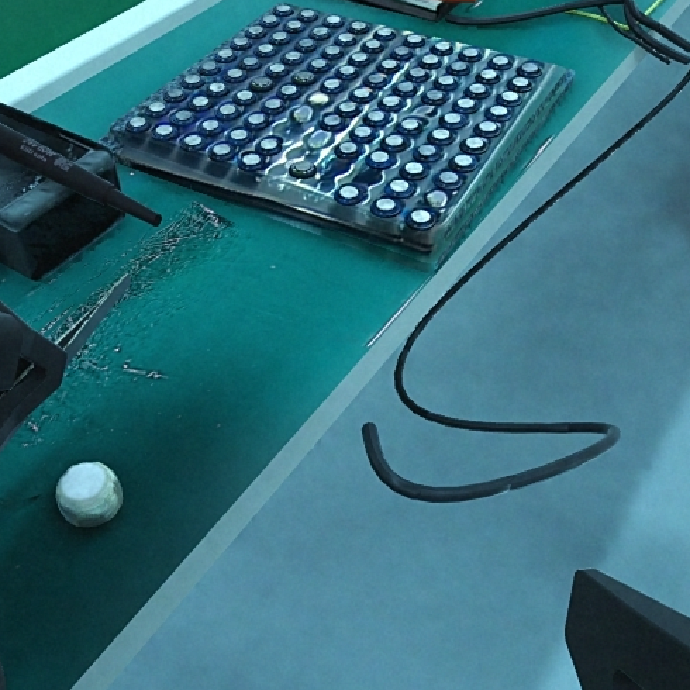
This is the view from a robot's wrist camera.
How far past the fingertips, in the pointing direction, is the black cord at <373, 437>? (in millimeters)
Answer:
124 mm
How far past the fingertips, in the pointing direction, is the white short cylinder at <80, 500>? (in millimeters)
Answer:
151 mm
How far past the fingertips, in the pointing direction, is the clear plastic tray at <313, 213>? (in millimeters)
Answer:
315 mm
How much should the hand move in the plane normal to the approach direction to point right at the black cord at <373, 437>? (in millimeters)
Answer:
right: 39 mm and down: 40 mm
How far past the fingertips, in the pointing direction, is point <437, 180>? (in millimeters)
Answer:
321 mm
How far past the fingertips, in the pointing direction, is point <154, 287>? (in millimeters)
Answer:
279 mm
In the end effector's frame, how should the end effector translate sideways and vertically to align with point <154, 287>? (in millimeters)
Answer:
left: 47 mm and down: 41 mm
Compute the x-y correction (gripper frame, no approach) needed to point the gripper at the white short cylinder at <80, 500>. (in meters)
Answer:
left: 0.066 m and down: 0.081 m
